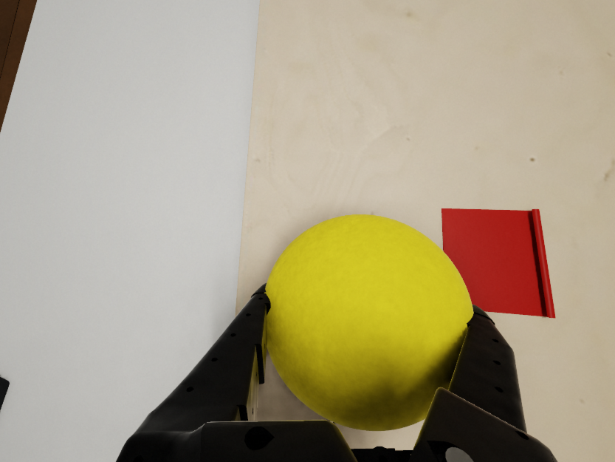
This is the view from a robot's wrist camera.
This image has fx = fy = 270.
how far past the yellow ball at (351, 299) is the surface at (48, 363), depth-wise
I need it in metres. 0.064
For the surface at (86, 199) and the surface at (569, 216), which is farther from the camera? surface at (86, 199)
What's the depth to the surface at (253, 184) in metres? 0.148
